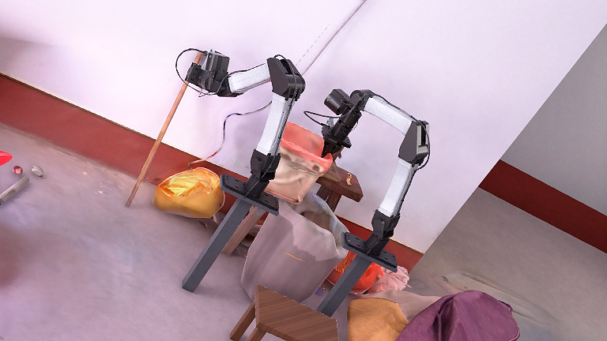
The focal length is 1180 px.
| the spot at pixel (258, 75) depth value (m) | 3.72 |
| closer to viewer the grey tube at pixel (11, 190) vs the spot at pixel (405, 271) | grey tube at pixel (11, 190) |
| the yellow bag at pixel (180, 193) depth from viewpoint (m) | 4.19 |
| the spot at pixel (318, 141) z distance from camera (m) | 4.03 |
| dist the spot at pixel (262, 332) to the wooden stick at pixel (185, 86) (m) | 0.95 |
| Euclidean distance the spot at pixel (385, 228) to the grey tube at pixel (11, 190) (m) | 1.22 |
